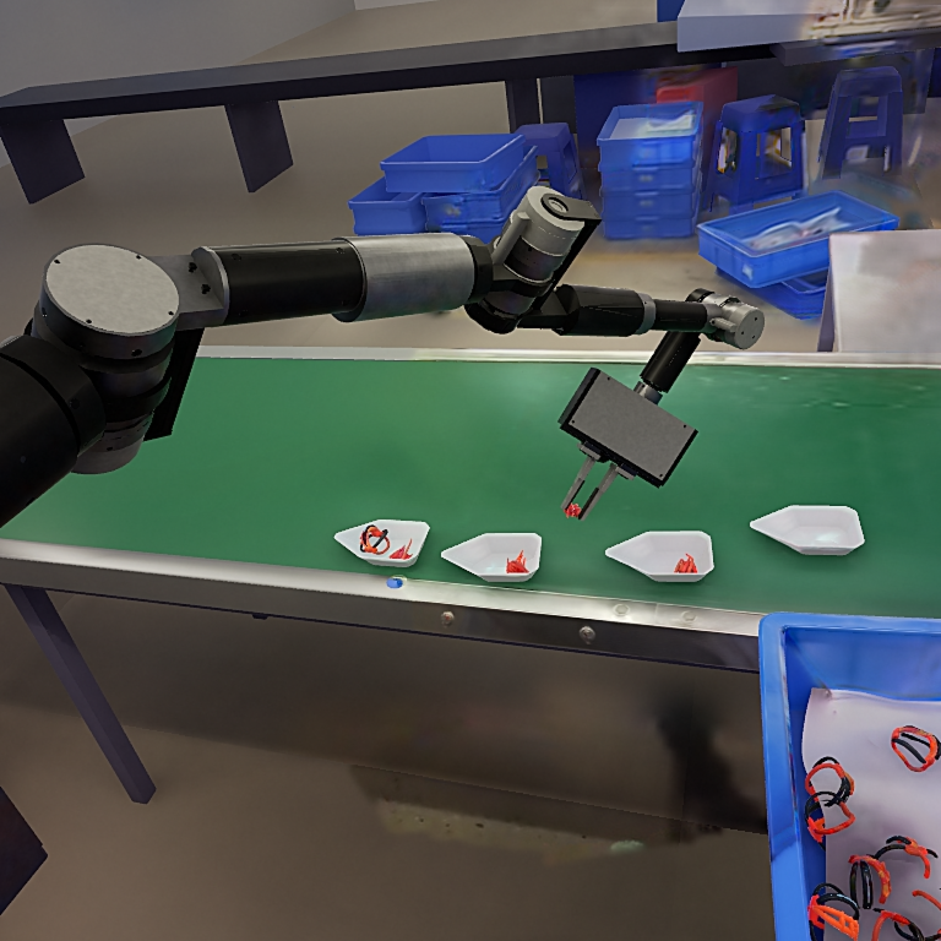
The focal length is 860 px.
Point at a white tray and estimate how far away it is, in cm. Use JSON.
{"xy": [636, 550], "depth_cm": 112.9}
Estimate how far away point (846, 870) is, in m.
0.74
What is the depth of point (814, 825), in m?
0.77
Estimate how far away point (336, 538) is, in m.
1.22
